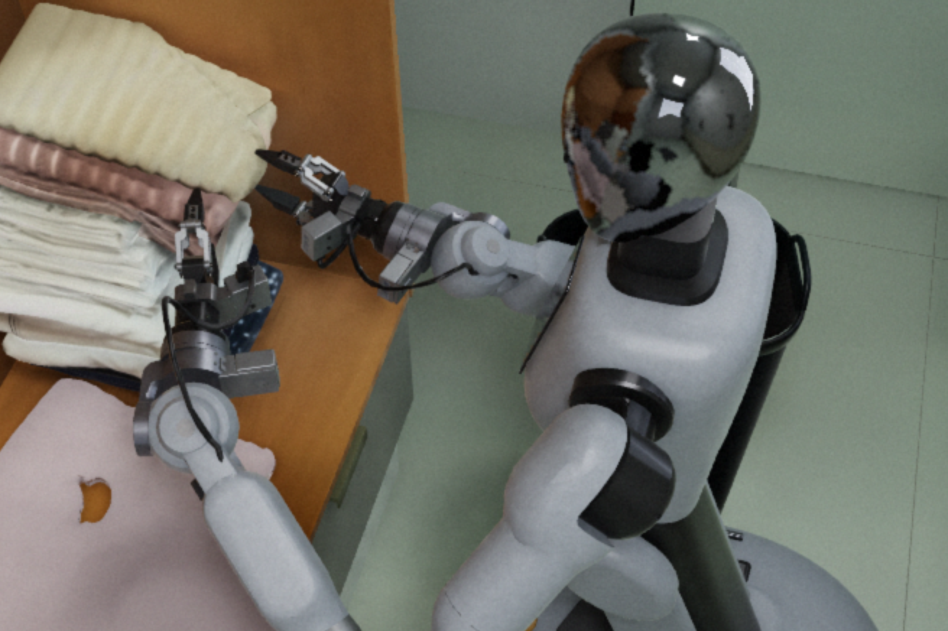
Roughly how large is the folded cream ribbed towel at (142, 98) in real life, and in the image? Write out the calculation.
True size ≈ 36.2 cm
Endpoints: (5, 54), (262, 137)
Apparent size = √((262 − 5)² + (137 − 54)²) = 270 px
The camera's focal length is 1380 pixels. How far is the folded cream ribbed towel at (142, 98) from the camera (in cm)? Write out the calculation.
Distance from the camera = focal length × true size / apparent size = 1380 × 36.2 / 270 = 185.0 cm
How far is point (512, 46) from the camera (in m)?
2.965
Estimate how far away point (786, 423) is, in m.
2.600
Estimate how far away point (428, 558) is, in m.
2.464
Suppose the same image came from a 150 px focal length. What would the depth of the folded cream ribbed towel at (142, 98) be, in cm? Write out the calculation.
Distance from the camera = focal length × true size / apparent size = 150 × 36.2 / 270 = 20.1 cm
